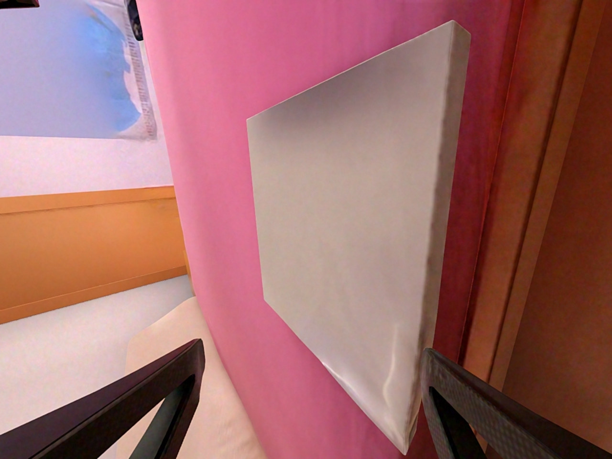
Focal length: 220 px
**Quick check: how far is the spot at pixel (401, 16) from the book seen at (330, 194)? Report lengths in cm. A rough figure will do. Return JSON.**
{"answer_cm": 12}

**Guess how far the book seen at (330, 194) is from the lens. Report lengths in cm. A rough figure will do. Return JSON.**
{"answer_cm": 16}

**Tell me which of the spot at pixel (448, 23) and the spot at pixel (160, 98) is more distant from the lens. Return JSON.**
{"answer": "spot at pixel (160, 98)"}

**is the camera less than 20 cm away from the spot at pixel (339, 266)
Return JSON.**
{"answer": true}

